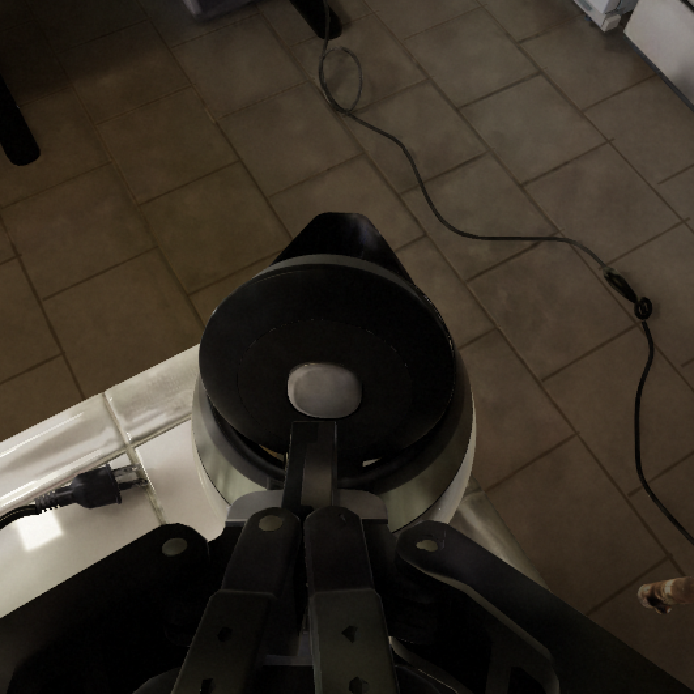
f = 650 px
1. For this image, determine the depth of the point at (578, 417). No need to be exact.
Somewhere near 1.46 m.
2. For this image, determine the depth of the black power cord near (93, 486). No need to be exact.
Somewhere near 0.43 m.
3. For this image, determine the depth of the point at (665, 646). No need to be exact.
Somewhere near 1.27 m.
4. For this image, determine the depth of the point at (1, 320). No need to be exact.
Somewhere near 1.54 m.
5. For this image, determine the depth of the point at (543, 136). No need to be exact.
Somewhere near 1.80 m.
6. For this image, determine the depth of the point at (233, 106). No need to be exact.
Somewhere near 1.83 m.
